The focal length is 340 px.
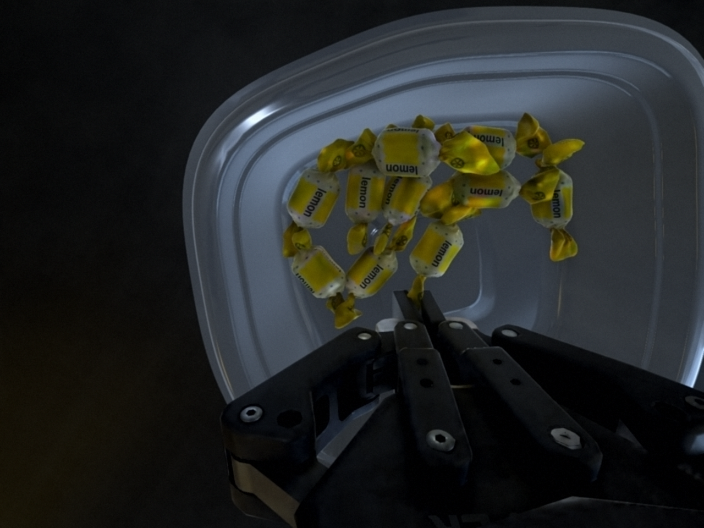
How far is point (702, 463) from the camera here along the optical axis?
77 millimetres

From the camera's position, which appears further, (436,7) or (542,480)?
(436,7)

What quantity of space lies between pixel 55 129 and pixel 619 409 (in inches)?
9.09

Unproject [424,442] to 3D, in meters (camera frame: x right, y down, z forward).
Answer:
(0.015, 0.036, 0.068)

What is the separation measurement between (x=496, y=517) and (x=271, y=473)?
0.154 ft

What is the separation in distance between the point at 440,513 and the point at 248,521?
0.211 m

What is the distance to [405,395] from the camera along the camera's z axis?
8.4 cm

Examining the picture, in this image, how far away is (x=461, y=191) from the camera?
0.141m

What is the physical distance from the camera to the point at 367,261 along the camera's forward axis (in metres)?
0.151

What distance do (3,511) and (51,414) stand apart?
0.087 metres

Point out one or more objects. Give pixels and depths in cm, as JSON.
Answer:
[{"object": "sweet", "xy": [446, 232], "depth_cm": 14.7}]

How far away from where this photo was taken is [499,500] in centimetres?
6.3

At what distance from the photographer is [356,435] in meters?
0.082

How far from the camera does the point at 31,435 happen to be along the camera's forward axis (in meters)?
0.194

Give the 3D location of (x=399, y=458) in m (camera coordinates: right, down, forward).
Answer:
(0.010, 0.041, 0.071)

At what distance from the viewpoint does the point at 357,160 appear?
0.450ft

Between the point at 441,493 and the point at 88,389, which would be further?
the point at 88,389

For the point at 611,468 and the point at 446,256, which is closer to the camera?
the point at 611,468
